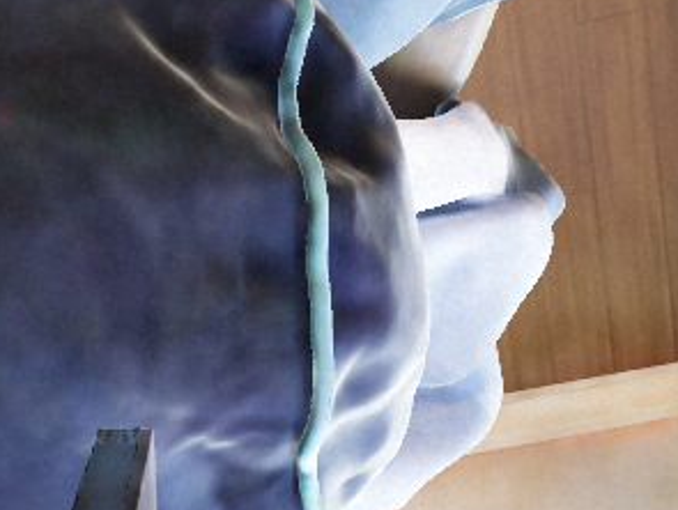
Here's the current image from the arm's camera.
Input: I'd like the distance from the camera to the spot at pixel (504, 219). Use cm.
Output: about 44.0 centimetres
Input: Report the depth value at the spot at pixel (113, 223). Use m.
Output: about 0.225 metres
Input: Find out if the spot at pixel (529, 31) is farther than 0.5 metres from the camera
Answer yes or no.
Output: yes
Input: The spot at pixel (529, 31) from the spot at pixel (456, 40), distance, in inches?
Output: about 26.5 inches
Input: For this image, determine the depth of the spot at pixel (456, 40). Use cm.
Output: about 44.4 centimetres
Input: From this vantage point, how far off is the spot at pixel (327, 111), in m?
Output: about 0.272 metres
